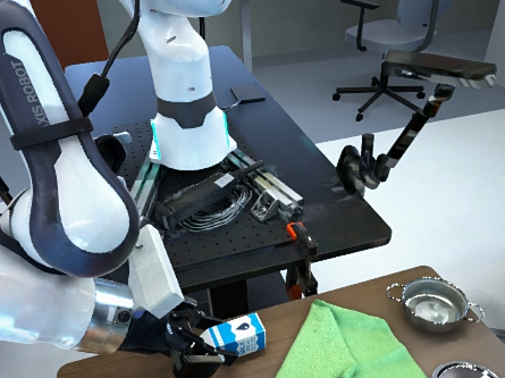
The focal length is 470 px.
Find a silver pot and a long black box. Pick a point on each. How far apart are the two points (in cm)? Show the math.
Silver pot: pixel (446, 309), depth: about 73.9 cm
Long black box: pixel (218, 189), depth: about 86.7 cm
Offset across the image: about 42.9 cm
Depth offset = 86.7 - 73.9 = 12.8 cm
Straight-line distance = sqrt(offset across the image^2 + depth offset^2) = sqrt(42.9^2 + 12.8^2) = 44.8 cm
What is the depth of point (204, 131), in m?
0.92
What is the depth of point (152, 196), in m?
0.92
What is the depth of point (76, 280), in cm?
51.1
